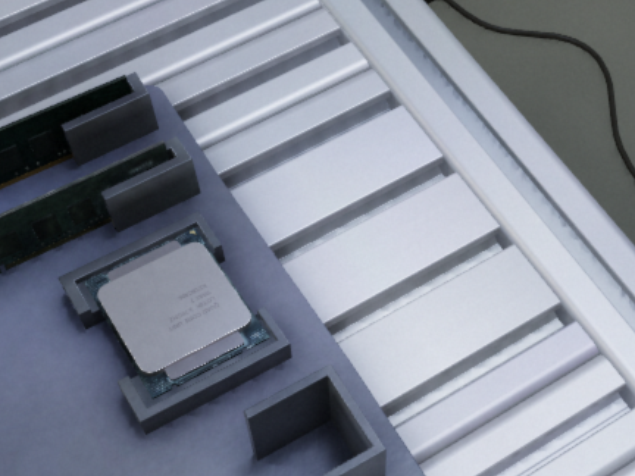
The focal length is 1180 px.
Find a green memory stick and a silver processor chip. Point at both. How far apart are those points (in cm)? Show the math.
Green memory stick: pixel (53, 210), depth ≈ 42.6 cm
Silver processor chip: pixel (185, 303), depth ≈ 41.9 cm
Gap in the image plane ≈ 5.9 cm
Depth gap = 42.6 - 41.9 = 0.7 cm
Straight-line distance = sqrt(gap in the image plane^2 + depth gap^2) = sqrt(5.9^2 + 0.7^2) = 5.9 cm
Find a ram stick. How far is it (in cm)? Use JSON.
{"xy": [47, 147], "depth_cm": 45.1}
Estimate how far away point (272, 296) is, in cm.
43.6
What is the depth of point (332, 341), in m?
0.428
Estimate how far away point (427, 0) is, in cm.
138.6
